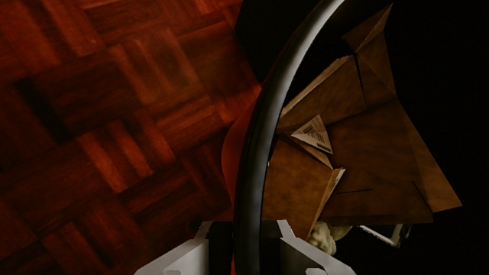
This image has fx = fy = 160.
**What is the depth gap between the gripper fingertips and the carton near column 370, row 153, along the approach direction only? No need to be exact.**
12 cm

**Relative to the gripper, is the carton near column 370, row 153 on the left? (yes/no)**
No

